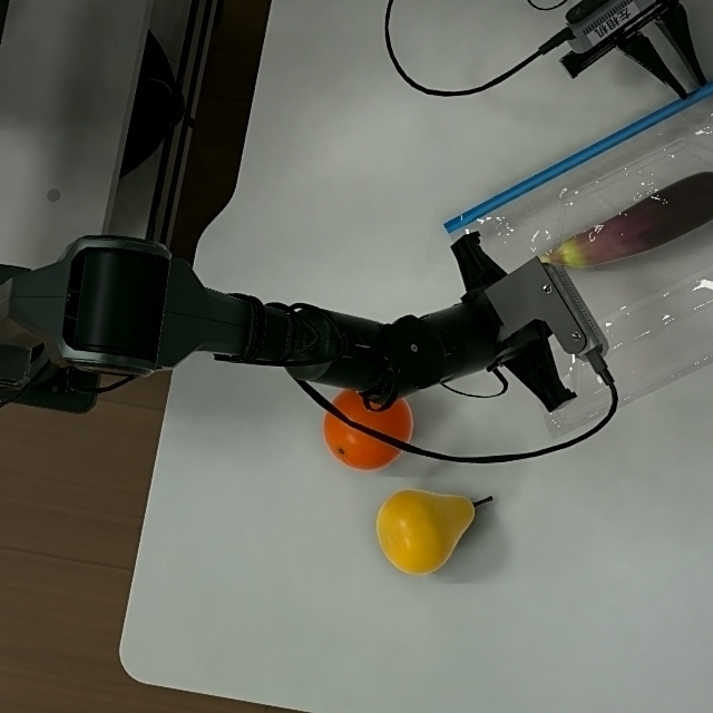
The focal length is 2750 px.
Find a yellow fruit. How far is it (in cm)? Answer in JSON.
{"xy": [413, 528], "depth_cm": 234.1}
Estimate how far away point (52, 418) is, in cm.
318.8
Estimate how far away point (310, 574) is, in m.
2.411
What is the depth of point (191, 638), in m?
2.407
